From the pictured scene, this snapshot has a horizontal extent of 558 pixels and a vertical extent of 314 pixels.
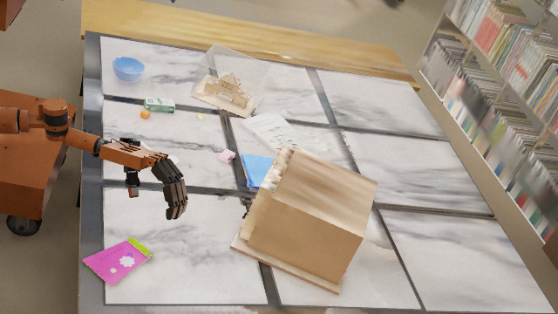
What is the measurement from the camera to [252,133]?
2.980 m

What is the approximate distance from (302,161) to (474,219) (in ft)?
3.218

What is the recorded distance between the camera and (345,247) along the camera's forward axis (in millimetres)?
2246

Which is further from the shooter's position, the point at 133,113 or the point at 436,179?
the point at 436,179

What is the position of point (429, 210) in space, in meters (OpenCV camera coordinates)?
(0.662, 0.236, 2.914)

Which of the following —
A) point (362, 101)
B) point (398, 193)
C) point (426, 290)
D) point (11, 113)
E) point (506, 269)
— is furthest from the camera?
point (362, 101)

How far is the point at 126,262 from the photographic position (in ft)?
7.070

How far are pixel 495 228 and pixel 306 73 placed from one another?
4.312 ft

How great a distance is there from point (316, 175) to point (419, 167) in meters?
0.955

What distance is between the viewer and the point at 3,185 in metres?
2.372

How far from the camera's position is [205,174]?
265.1 cm

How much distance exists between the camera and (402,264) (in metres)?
2.563

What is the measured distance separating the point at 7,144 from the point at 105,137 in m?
0.367

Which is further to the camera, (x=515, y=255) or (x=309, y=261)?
(x=515, y=255)

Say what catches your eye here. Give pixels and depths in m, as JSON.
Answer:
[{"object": "wooden box", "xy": [309, 200], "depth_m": 2.270}, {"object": "clear display case", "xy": [236, 74], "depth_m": 3.007}, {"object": "green white box", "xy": [162, 104], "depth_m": 2.898}, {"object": "flat pink packet", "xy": [121, 265], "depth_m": 2.137}, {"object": "blue bowl", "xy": [129, 67], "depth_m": 3.076}]

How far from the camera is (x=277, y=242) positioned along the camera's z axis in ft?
7.598

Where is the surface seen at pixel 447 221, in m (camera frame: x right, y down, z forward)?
(0.735, 0.283, 2.884)

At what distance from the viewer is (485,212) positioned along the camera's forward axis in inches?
119.43
